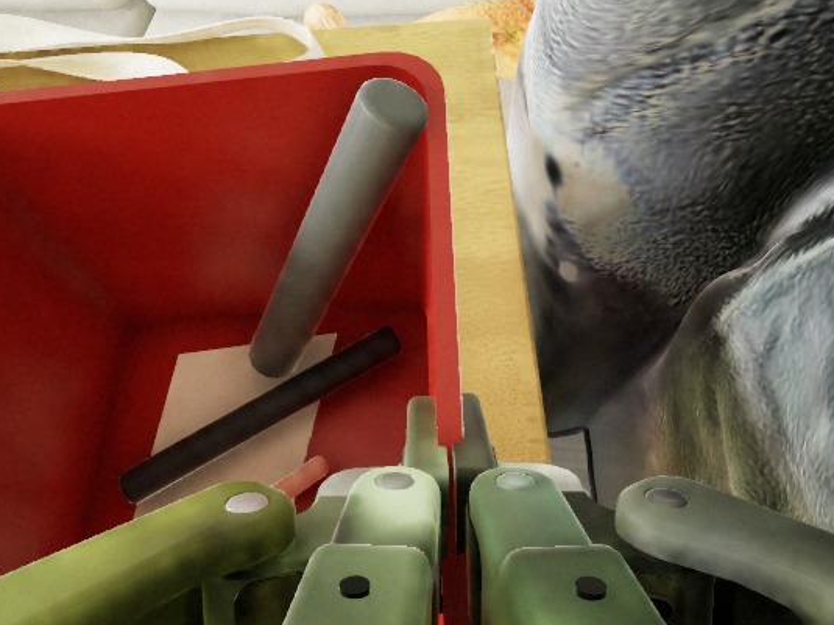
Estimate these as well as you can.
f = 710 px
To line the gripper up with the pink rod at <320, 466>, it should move 32 millimetres left and 30 millimetres down.
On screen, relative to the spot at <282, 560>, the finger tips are higher.
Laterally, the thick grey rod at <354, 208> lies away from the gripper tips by 19 millimetres left.
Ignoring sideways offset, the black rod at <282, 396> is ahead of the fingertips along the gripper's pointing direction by 65 millimetres.
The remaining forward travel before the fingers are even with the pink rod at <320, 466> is 55 millimetres.
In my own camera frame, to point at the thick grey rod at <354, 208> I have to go up.
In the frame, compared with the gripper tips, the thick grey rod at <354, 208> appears higher.
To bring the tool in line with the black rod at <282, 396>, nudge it left.
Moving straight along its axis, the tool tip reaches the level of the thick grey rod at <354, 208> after 27 millimetres.
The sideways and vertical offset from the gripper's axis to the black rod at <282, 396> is 44 millimetres left and 13 millimetres down.
